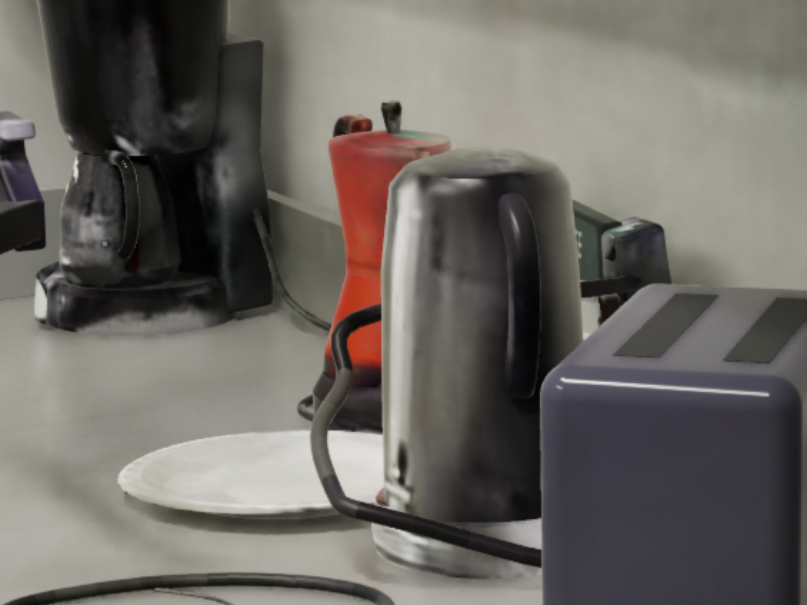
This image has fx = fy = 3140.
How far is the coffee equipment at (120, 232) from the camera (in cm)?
293.4
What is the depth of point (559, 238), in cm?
208.6
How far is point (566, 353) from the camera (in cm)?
209.7
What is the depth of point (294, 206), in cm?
286.8
